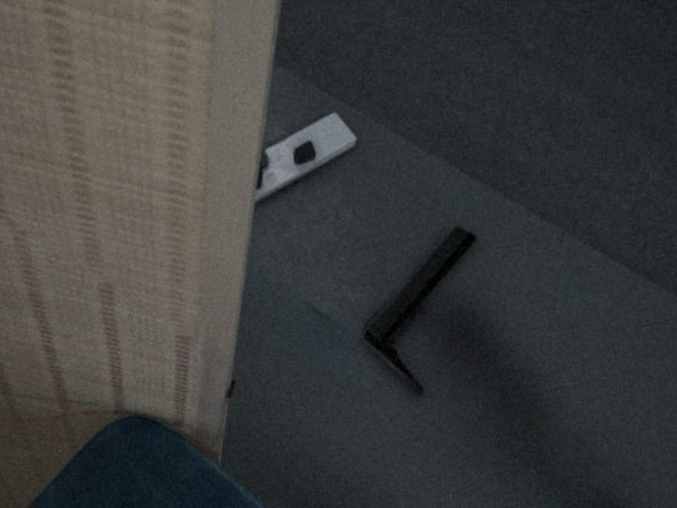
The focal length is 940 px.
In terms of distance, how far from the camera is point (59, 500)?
954mm

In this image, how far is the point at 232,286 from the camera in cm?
71.2

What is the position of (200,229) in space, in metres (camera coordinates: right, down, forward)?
(-0.097, -0.017, 0.655)

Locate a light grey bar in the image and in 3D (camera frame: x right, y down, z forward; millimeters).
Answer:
[329,141], at (-20, -251, 2096)

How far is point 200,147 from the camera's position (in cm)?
57.0

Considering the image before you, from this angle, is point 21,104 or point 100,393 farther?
point 100,393

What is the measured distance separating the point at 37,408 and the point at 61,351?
205 mm

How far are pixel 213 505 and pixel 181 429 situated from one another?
0.097 m

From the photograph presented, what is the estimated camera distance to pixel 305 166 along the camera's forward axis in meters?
2.054

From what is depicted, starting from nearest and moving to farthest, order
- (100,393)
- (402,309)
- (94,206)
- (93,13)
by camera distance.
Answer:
(93,13)
(94,206)
(100,393)
(402,309)

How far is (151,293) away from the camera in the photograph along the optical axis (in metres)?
0.756

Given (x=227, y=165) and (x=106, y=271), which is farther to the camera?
(x=106, y=271)

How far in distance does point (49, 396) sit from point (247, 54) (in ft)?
2.160

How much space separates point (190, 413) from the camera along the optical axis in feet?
3.222

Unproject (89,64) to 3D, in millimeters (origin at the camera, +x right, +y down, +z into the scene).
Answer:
(-140, -107, 521)

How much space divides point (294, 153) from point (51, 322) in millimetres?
1248

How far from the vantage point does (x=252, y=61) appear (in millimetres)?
491

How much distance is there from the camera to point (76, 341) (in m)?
0.874
